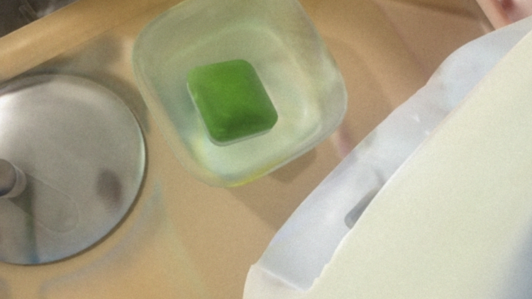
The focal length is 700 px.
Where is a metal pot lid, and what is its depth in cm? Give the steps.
Location: (48, 183)
Edges: (4, 262), (26, 78)
Span in the image = √((26 − 4)² + (262 − 78)²) = 185 px
True span ≈ 15.2 cm
Distance = focal length × true span ÷ span in the image = 700 × 15.2 ÷ 185 = 57.5 cm
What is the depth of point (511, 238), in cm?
18.7
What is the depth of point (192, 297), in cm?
57.1
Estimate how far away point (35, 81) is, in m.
0.590
